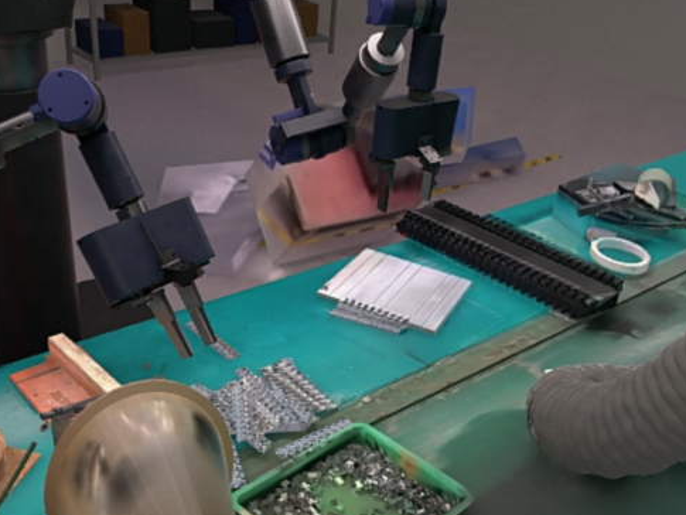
<question>The black comb rack located at column 485, row 251 or pixel column 292, row 375, farther from camera?</question>
<answer>The black comb rack located at column 485, row 251</answer>
<question>Q: distance between the black comb rack located at column 485, row 251 and pixel column 0, row 55?</question>
<answer>0.82 meters</answer>
<question>What's farther from the viewpoint: pixel column 191, row 324 or pixel column 316, row 208?</question>
<answer>Pixel column 316, row 208</answer>
<question>how far is it pixel column 361, row 426 to pixel column 316, row 208</question>
<answer>1.82 meters</answer>
<question>Between pixel column 369, row 268 and pixel column 292, row 375, how far is it?</question>
<answer>0.33 meters</answer>
<question>Is pixel column 0, row 55 farther from the camera than pixel column 361, row 426? Return a boolean.</question>
<answer>True</answer>
